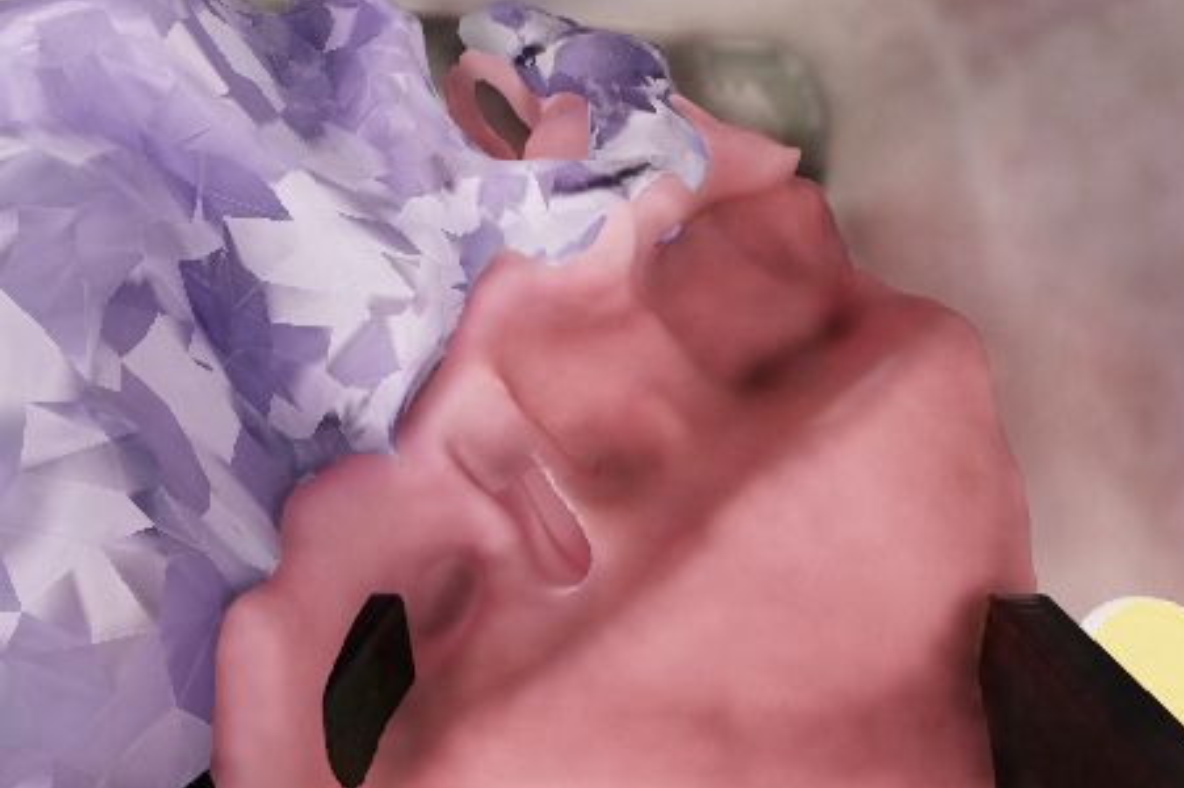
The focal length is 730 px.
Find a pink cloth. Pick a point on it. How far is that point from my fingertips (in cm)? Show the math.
Where the fingertips would meet: at (694, 636), depth ≈ 9.6 cm
Pink cloth: at (691, 692), depth ≈ 7.9 cm
Forward = object depth − fingertip depth = 7.9 − 9.6 = -1.7 cm
Right of the fingertips ≈ -0.1 cm
Down from the fingertips ≈ 0.3 cm
Distance = √(forward² + right² + down²) = √((-1.7)² + (-0.1)² + 0.3²) = 1.7 cm
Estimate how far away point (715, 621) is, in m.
0.077
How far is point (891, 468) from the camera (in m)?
0.082
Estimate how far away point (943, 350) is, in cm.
8.4
